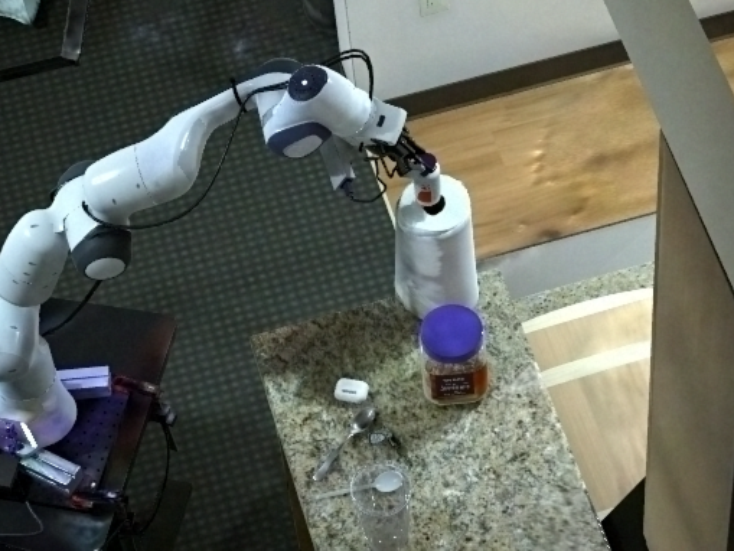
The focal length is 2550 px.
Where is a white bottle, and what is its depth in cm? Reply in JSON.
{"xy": [427, 185], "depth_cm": 450.7}
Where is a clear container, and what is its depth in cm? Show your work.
Location: (381, 515)
Edge pixels: (354, 505), (409, 505)
Apparent span = 409 − 354 = 55 px
Actual span ≈ 9.3 cm
Distance = focal length × actual span / apparent span = 2550 × 9.3 / 55 = 431.2 cm
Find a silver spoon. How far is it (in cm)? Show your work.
Location: (368, 414)
Edge pixels: (313, 477), (373, 408)
Apparent span = √((373 − 313)² + (477 − 408)²) = 91 px
Actual span ≈ 17.3 cm
Distance = focal length × actual span / apparent span = 2550 × 17.3 / 91 = 484.8 cm
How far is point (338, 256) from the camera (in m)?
6.059
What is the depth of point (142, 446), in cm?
575.9
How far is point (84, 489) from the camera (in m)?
4.818
